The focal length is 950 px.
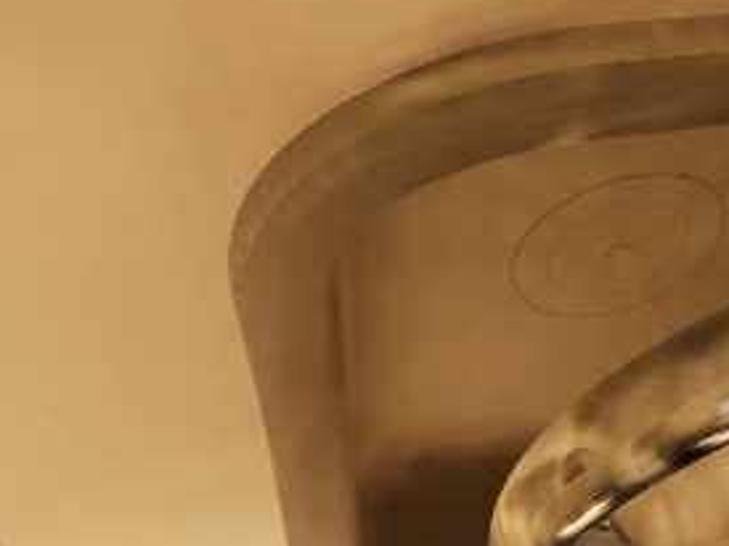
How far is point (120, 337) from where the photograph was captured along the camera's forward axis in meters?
0.132

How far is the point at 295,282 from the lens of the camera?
0.118 metres

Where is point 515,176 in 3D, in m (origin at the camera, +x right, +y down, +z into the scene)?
(0.035, -0.022, 0.214)

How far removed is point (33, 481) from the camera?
0.159 m

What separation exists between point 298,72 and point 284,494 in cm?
9.0

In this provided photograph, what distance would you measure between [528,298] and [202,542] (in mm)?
109

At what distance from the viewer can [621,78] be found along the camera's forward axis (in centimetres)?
9.9

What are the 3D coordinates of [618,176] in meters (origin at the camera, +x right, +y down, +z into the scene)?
(0.060, -0.023, 0.219)

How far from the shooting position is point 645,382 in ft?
0.292

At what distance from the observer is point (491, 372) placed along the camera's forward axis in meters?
0.281

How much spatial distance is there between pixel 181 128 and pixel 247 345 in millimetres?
38

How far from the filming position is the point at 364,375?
256 millimetres

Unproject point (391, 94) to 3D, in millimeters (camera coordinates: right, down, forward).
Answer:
(3, -19, 102)

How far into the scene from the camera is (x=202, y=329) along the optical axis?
0.438ft

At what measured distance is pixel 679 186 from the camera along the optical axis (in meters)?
0.225
